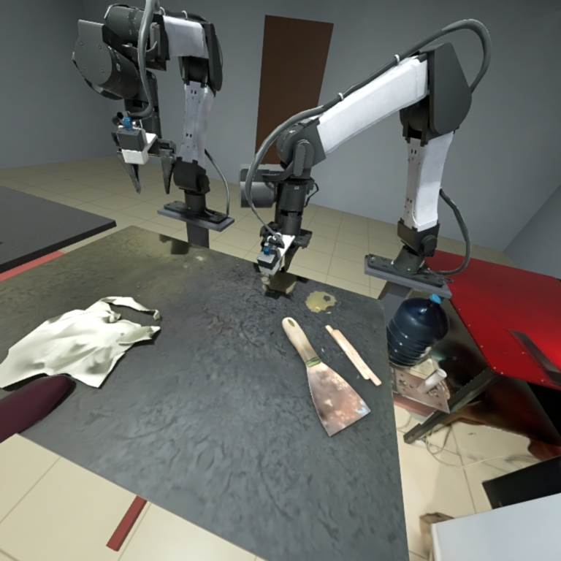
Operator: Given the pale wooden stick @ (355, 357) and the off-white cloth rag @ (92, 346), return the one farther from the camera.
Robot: pale wooden stick
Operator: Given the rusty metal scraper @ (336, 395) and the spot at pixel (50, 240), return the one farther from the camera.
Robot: spot at pixel (50, 240)
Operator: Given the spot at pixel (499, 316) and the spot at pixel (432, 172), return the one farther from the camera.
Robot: spot at pixel (499, 316)
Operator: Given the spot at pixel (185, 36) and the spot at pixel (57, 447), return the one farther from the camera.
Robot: spot at pixel (185, 36)
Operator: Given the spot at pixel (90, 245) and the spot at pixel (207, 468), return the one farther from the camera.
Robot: spot at pixel (90, 245)
